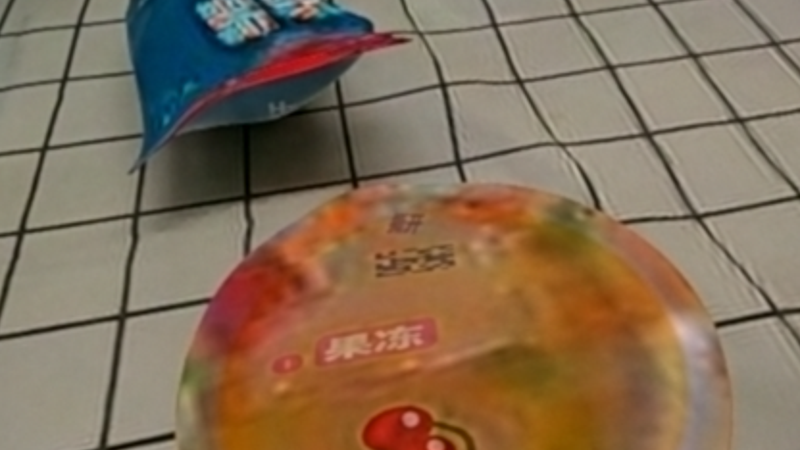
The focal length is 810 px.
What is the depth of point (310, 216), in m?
0.156
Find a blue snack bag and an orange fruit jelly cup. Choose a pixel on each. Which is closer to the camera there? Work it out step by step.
Blue snack bag: pixel (254, 31), depth ≈ 27.4 cm
Orange fruit jelly cup: pixel (333, 399), depth ≈ 12.6 cm
Depths: 12.6 < 27.4
Closer to the camera: orange fruit jelly cup
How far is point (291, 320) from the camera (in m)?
0.138
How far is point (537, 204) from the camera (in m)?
0.159
